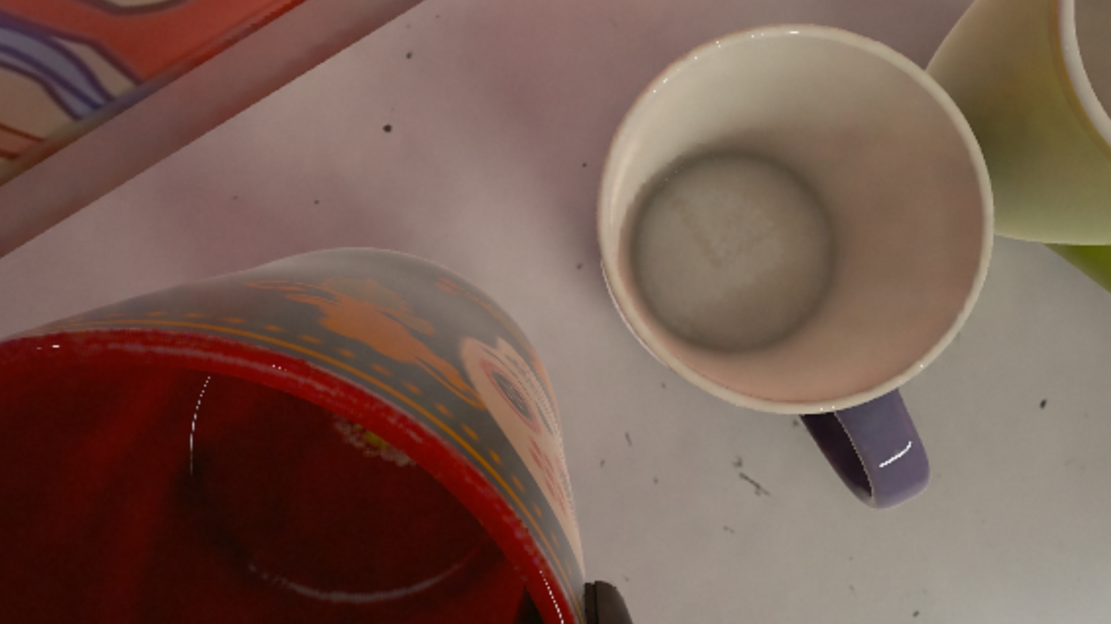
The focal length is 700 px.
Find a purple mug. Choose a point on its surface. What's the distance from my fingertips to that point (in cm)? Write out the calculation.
Where the fingertips would meet: at (568, 614), depth ~ 9.7 cm
Purple mug: at (748, 201), depth ~ 23.4 cm
Ahead = object depth - fingertip depth = 23.4 - 9.7 = 13.7 cm
Right of the fingertips ~ 5.9 cm
Down from the fingertips ~ -7.5 cm
Straight-line distance = sqrt(ahead**2 + right**2 + down**2) = sqrt(13.7**2 + 5.9**2 + (-7.5)**2) = 16.7 cm
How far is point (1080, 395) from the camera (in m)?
0.23
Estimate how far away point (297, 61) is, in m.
0.27
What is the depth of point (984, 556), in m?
0.23
